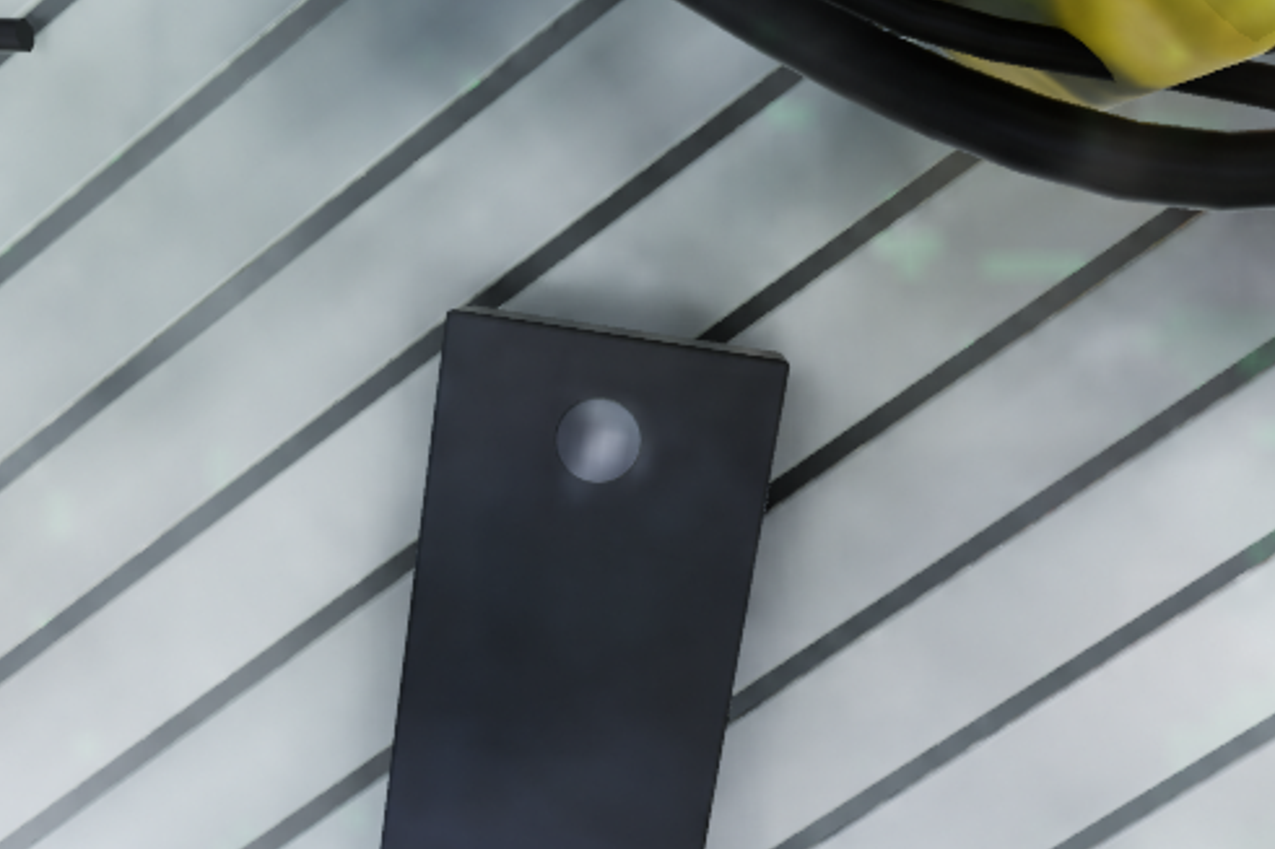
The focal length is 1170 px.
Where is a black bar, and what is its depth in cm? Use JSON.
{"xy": [632, 559], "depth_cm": 20.0}
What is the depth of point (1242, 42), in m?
0.123
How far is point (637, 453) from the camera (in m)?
0.197
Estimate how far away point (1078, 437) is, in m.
0.213
